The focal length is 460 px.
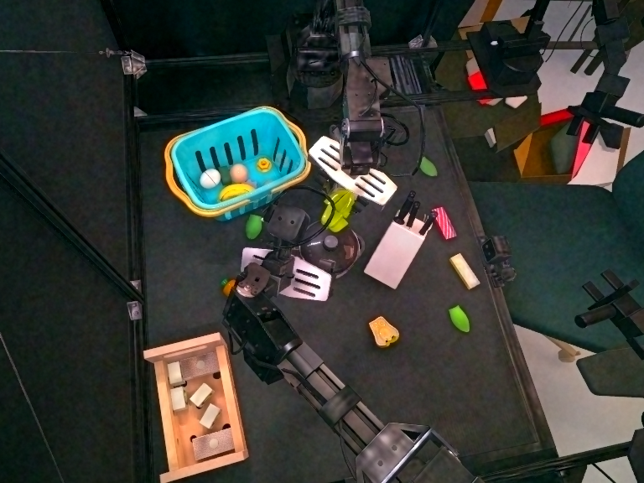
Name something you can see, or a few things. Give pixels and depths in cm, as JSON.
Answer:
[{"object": "white block", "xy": [206, 392], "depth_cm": 80.8}, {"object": "knife block", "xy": [401, 249], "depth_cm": 89.1}, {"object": "blue basket", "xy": [205, 137], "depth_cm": 93.4}]

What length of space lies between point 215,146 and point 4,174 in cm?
55.0

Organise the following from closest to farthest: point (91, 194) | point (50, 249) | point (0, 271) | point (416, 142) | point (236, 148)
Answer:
point (0, 271)
point (50, 249)
point (91, 194)
point (236, 148)
point (416, 142)

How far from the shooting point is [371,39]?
125.1 centimetres

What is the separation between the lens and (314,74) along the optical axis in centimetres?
102.9

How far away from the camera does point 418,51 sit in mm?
1227

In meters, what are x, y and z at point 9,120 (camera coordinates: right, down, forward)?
(-0.346, -0.134, 0.505)

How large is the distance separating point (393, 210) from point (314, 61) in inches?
14.63

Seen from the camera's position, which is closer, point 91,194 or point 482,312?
point 91,194

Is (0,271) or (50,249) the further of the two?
(50,249)

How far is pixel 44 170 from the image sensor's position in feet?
1.90

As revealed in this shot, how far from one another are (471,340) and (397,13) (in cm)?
82.9

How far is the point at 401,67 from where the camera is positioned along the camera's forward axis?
3.962 feet

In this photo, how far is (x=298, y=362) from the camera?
0.51 m

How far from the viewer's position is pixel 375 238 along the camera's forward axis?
100.7 centimetres

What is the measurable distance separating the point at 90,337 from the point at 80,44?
50.5cm

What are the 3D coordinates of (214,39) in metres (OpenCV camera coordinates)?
(-0.273, -0.510, 1.153)

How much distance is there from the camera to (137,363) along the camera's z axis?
844mm
